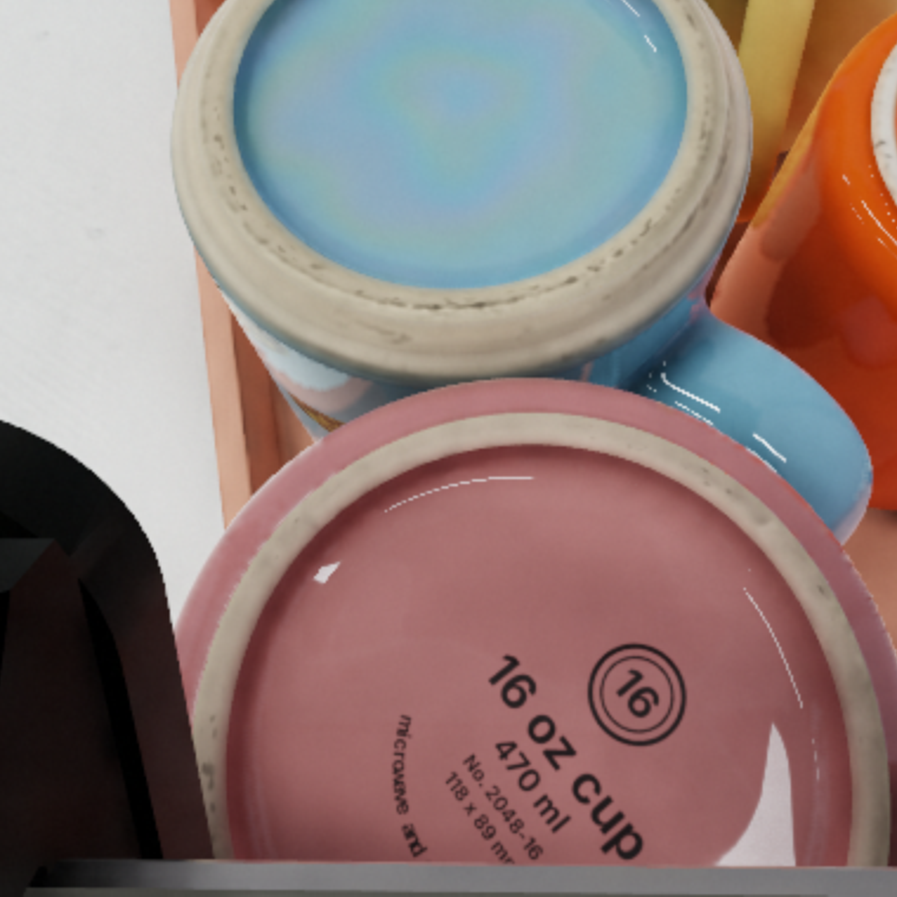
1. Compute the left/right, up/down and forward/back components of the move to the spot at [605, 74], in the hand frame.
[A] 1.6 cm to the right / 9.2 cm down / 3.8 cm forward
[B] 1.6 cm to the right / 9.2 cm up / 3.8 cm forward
[B] 1.6 cm to the right / 9.2 cm up / 3.8 cm forward
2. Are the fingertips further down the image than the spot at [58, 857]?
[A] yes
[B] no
[B] no
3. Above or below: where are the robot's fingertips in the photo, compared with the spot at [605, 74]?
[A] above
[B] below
[B] below
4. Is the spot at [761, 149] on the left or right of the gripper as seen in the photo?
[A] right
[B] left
[A] right
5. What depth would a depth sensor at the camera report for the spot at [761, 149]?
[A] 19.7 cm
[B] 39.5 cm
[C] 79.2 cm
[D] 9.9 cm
[A] 19.7 cm
